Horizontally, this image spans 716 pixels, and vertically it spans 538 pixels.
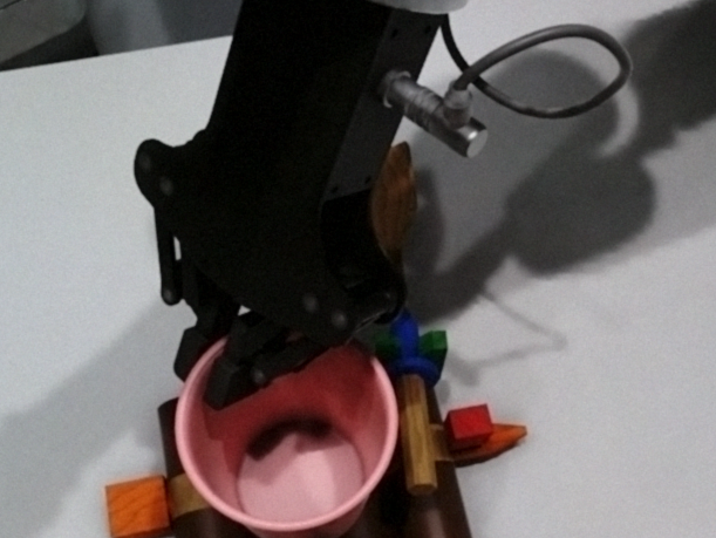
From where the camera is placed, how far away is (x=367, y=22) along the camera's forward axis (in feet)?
0.784

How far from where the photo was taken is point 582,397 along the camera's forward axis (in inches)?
17.50

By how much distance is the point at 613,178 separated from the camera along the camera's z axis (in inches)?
19.43

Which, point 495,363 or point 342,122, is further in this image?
point 495,363

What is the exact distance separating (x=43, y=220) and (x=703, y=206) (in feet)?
1.052

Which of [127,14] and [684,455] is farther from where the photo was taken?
[127,14]

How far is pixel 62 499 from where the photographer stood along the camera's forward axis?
426mm

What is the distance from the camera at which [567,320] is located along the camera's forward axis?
461 millimetres

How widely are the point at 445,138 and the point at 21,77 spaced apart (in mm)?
346

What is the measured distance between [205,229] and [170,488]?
0.158m

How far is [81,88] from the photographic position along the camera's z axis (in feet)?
1.700

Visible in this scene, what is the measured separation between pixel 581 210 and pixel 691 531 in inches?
6.28

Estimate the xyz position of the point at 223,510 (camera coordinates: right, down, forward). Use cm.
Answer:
(-4.0, 7.2, 29.3)

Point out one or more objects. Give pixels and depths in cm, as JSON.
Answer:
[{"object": "wedge", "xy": [466, 435], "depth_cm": 38.8}]

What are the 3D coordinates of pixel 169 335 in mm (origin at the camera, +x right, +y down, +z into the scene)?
(-87, 31, 459)

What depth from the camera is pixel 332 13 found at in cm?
24.5

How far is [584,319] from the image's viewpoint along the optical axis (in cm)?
46.1

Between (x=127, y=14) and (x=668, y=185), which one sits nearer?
(x=668, y=185)
